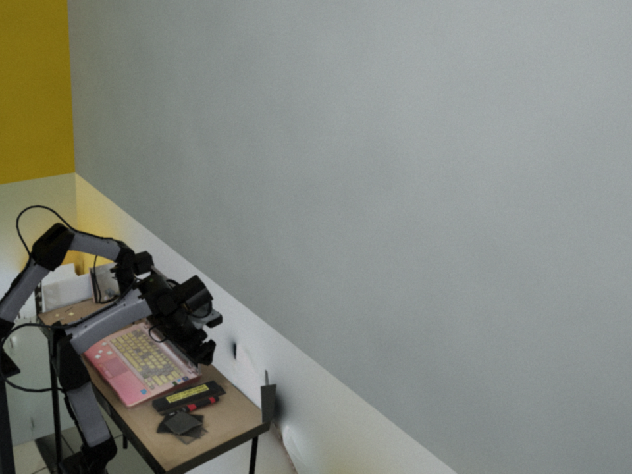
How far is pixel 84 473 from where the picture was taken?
1.57 m

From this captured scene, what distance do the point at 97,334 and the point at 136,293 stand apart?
12.1cm

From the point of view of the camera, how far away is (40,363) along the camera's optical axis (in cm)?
272.6

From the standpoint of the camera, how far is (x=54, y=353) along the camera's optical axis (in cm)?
143.4

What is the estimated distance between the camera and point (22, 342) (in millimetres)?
2687

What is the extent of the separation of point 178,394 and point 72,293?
25.18 inches

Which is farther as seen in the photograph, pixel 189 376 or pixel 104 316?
pixel 189 376

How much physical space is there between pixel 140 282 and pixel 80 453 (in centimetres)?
54.8

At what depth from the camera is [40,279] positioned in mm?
1956

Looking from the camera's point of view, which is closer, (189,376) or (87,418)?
(87,418)

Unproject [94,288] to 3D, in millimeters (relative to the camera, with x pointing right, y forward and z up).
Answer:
(-798, 2317, -186)

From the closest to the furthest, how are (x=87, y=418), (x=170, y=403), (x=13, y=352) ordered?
(x=87, y=418), (x=170, y=403), (x=13, y=352)

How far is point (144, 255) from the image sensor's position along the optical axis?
2201 millimetres

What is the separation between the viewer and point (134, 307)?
1426 mm

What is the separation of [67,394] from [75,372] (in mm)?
74

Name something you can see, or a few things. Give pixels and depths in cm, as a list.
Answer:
- long black box [209,389]: 196.7 cm

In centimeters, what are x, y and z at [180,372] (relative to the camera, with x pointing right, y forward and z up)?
(-42.2, 201.4, -42.1)

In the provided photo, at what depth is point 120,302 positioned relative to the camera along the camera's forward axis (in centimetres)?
143.0
